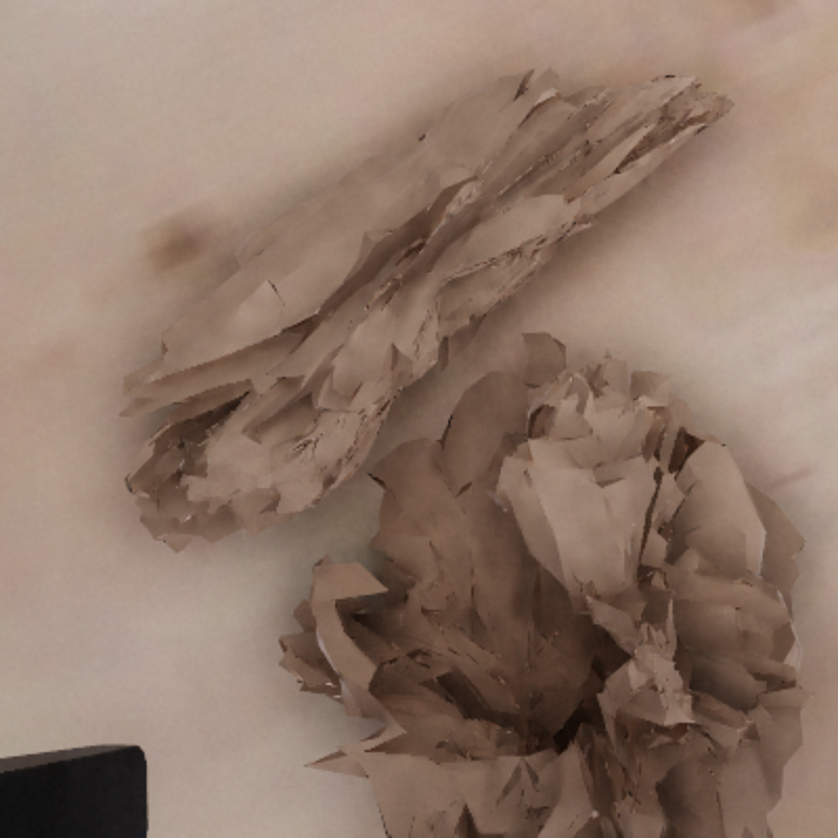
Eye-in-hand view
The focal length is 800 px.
Q: fingertip offset to the flat brown crumpled paper near <306, 415> in gripper frame?
A) left: 2.9 centimeters / up: 3.4 centimeters / forward: 2.1 centimeters B) left: 2.9 centimeters / down: 3.4 centimeters / forward: 2.1 centimeters C) right: 2.9 centimeters / down: 3.4 centimeters / forward: 2.1 centimeters D) right: 2.9 centimeters / up: 3.4 centimeters / forward: 2.1 centimeters
=> A) left: 2.9 centimeters / up: 3.4 centimeters / forward: 2.1 centimeters
From the tips of the fingers, how far is it to the spot at <782, 223>?
A) 8.5 centimeters B) 4.0 centimeters
=> A) 8.5 centimeters
In the approach direction, what's the distance between the fingertips and the spot at <518, 765>?
A) 2.8 centimeters B) 1.4 centimeters
=> B) 1.4 centimeters
How much should the claw move across and up or down to aim at the spot at <321, 241>?
A) left: 2.7 centimeters / down: 5.6 centimeters B) left: 2.7 centimeters / up: 5.6 centimeters C) right: 2.7 centimeters / down: 5.6 centimeters D) right: 2.7 centimeters / up: 5.6 centimeters
=> B) left: 2.7 centimeters / up: 5.6 centimeters
Work out how far left or right the spot at <518, 765> is from the claw.
=> Left: 0.2 centimeters.
Is the spot at <321, 241> still farther away than 1 centimeter along the line the tool tip is pointing?
A) No B) Yes
=> B) Yes
